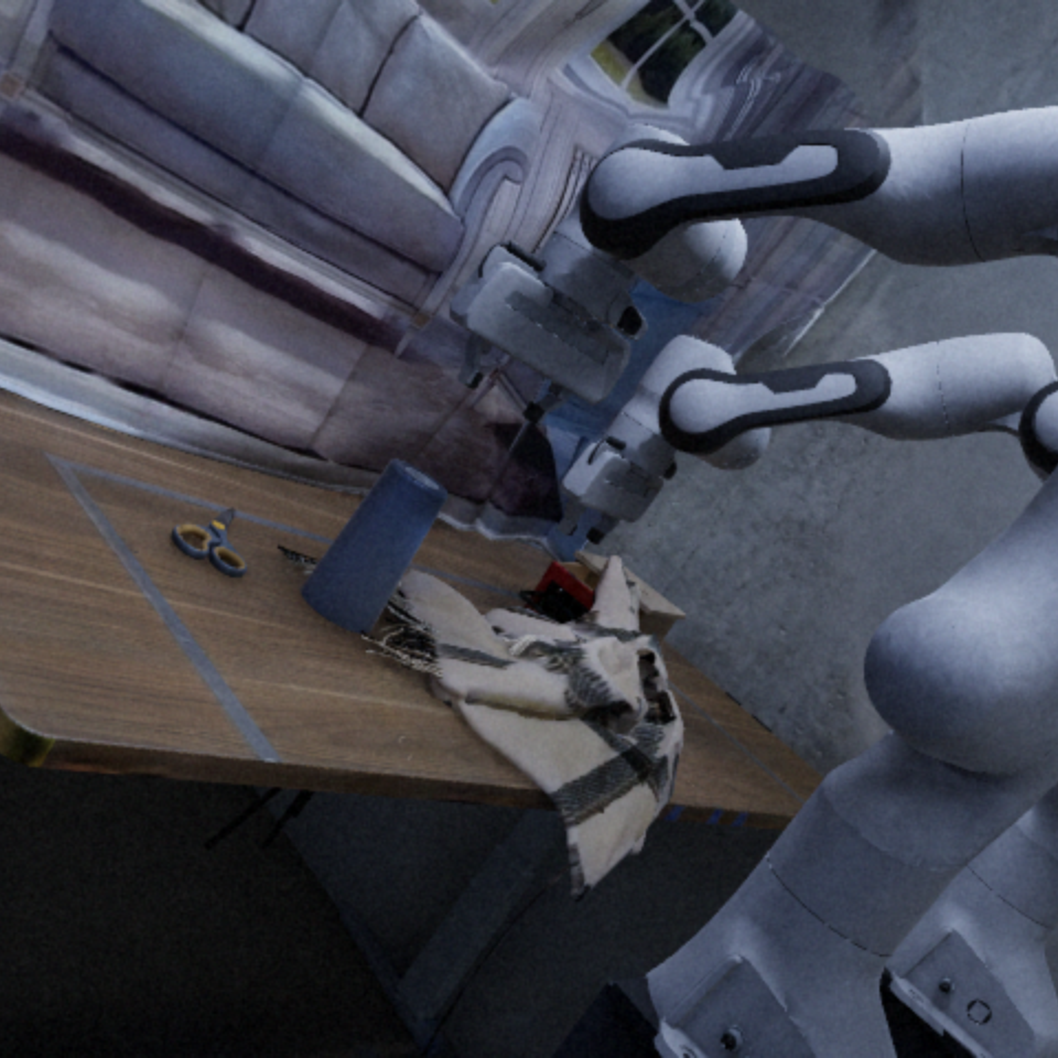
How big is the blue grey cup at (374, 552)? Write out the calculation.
Physical size ≈ 18.3 cm
Opposite edges: (328, 619), (429, 475)
Size in the image = √((429 - 328)² + (619 - 475)²) = 176 px
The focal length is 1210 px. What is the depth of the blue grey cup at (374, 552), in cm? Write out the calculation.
Distance = focal length × physical size / size in the image = 1210 × 18.3 / 176 = 125.8 cm
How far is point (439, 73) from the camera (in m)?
1.52
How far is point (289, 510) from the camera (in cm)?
153.0
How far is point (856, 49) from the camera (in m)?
2.24
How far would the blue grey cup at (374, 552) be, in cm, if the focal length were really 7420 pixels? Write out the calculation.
Distance = focal length × physical size / size in the image = 7420 × 18.3 / 176 = 771.5 cm
